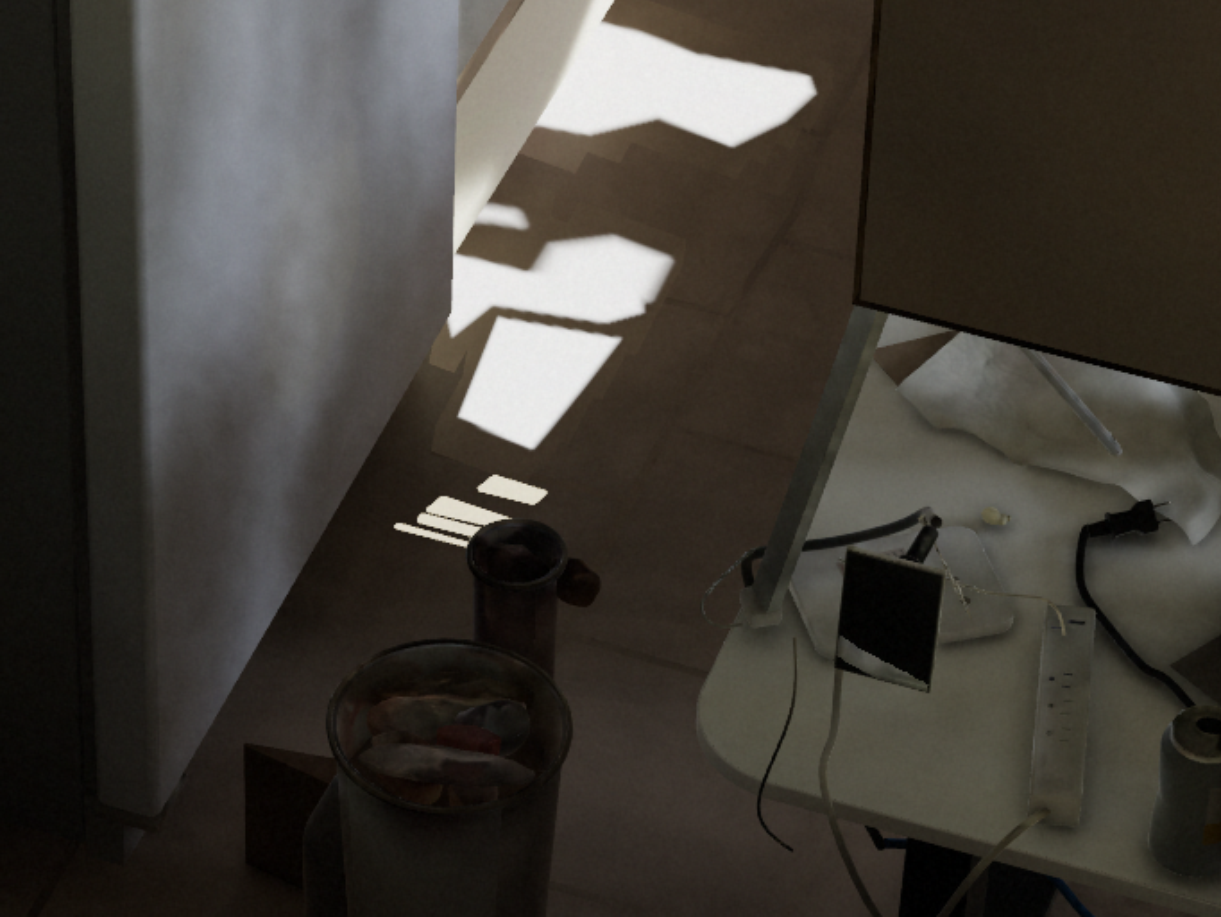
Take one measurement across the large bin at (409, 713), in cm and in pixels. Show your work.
Real size: about 17.8 cm
Edges: (338, 777), (560, 777)
Apparent size = 560 - 338 = 222 px
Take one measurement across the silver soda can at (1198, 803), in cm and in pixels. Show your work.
Real size: about 12.8 cm
Edges: (1188, 875), (1212, 705)
Apparent size = sqrt((1212 - 1188)^2 + (875 - 705)^2) = 172 px
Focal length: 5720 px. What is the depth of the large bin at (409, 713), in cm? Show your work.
Distance = focal length * real size / apparent size = 5720 * 17.8 / 222 = 458.6 cm
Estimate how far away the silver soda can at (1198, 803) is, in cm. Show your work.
Distance = focal length * real size / apparent size = 5720 * 12.8 / 172 = 425.7 cm
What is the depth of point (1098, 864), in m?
4.143
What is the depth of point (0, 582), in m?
4.907
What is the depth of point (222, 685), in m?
5.128
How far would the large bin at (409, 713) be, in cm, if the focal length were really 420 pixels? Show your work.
Distance = focal length * real size / apparent size = 420 * 17.8 / 222 = 33.7 cm
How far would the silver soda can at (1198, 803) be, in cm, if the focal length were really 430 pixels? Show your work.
Distance = focal length * real size / apparent size = 430 * 12.8 / 172 = 32.0 cm
